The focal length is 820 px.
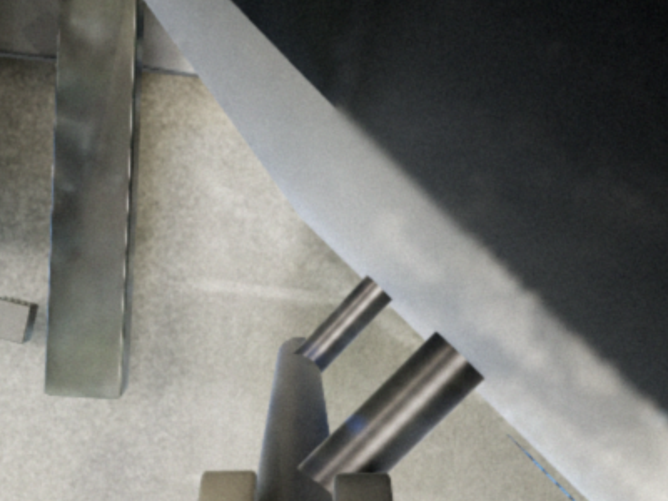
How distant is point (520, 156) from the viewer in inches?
3.69

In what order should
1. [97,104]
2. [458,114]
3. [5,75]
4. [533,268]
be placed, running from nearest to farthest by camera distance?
[458,114]
[533,268]
[97,104]
[5,75]

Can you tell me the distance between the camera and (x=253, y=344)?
665mm

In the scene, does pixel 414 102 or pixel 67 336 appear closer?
pixel 414 102

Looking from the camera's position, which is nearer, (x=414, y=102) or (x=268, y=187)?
(x=414, y=102)

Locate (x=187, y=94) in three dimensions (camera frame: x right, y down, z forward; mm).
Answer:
(-118, -126, 658)

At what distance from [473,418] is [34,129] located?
1.406 ft

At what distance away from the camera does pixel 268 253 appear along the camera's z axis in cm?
66.4

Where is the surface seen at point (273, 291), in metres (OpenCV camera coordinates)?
(-0.050, 0.034, 0.665)

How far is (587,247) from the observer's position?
0.338 feet

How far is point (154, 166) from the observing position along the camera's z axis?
2.161ft

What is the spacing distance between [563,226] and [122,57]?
1.822ft

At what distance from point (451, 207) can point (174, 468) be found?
0.559 meters

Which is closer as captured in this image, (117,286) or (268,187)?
(117,286)

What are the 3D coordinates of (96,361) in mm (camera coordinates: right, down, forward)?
(-182, 85, 616)

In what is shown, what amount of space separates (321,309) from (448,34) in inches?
23.30

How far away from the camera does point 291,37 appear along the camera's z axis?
0.084 meters

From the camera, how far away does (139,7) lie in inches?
24.18

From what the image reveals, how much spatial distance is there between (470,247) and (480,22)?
0.184ft

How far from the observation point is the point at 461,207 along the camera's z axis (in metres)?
0.152

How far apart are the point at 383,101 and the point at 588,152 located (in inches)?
2.32

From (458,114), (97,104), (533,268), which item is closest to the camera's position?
(458,114)

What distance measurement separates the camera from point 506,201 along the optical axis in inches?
4.64
